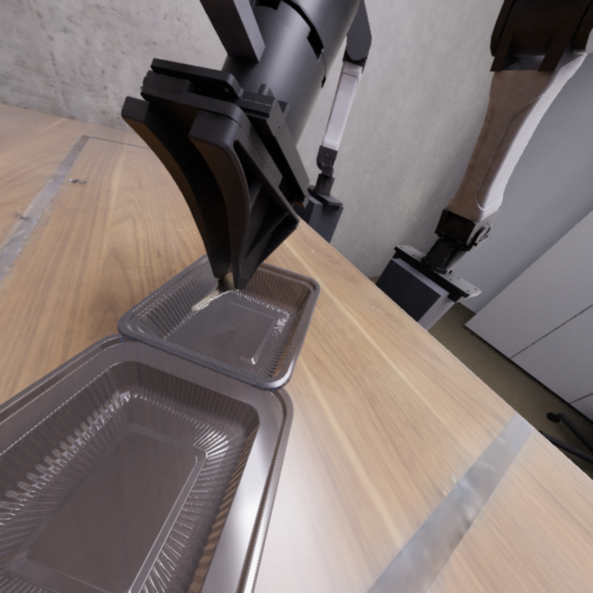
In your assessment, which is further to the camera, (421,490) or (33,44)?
(33,44)

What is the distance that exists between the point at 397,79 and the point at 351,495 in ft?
5.646

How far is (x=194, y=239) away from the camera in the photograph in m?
0.341

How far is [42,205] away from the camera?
30.5 cm

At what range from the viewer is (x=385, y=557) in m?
0.126

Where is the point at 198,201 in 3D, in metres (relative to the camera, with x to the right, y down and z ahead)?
(-0.067, -0.064, 0.141)

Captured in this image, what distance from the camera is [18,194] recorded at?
31.0 centimetres

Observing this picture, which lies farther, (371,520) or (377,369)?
(377,369)

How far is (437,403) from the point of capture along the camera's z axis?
22.1cm

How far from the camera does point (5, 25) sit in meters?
0.581

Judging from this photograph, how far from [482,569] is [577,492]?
0.145 meters

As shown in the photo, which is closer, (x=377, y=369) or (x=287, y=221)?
(x=287, y=221)

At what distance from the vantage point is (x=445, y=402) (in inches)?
8.84

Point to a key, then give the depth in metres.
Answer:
(224, 282), 0.193 metres

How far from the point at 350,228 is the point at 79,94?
5.066 ft

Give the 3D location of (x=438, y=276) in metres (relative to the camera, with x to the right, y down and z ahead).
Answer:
(0.314, -0.044, 0.462)

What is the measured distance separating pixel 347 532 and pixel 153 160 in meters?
0.860

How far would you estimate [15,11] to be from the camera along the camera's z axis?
575mm
